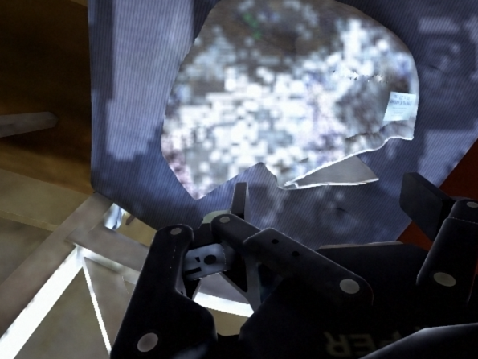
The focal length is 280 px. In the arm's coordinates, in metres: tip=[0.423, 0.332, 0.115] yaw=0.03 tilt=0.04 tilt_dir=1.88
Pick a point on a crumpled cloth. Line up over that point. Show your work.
Crumpled cloth: at (308, 117)
Going straight down, the gripper lands at: (311, 168)
Error right in the image: about -0.001 m
Error up in the image: about 0.034 m
Image right, in the arm's axes = (cos(yaw), sin(yaw)) = (cos(0.03), sin(0.03)) = (1.000, 0.030)
Image up, in the arm's axes = (-sin(yaw), cos(yaw)) = (-0.030, 1.000)
Move = error right * image right + error up * image up = -0.001 * (1.000, 0.030) + 0.034 * (-0.030, 1.000) = (-0.002, 0.034) m
New position = tip + move = (0.423, 0.332) + (-0.002, 0.034) = (0.421, 0.366) m
Length of the move = sqrt((-0.002)^2 + 0.034^2) = 0.034 m
Lined up before moving (within 0.02 m)? 0.034 >= 0.02, so no
